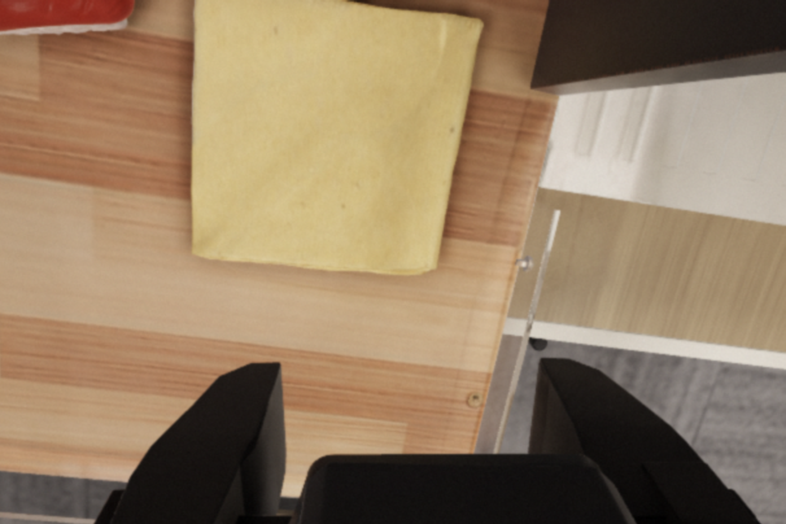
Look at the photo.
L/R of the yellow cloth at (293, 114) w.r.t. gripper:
Left.
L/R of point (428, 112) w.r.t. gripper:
Right.
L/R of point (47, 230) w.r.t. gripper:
Left.
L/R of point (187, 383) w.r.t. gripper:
Left.
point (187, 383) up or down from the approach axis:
Down.
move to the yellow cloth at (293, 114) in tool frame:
0.037 m left / 0.046 m up / 0.127 m forward.
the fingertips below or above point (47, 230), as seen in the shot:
Below.
